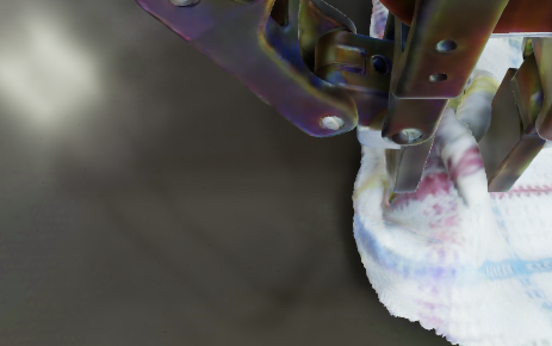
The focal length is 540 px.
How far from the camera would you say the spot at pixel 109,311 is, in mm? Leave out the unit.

187

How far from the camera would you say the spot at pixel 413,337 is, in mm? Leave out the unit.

185

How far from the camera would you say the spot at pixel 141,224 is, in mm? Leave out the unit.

203

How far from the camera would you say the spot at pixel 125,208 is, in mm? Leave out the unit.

206

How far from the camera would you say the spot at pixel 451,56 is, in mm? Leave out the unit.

90

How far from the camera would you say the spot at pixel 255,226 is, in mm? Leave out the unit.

203

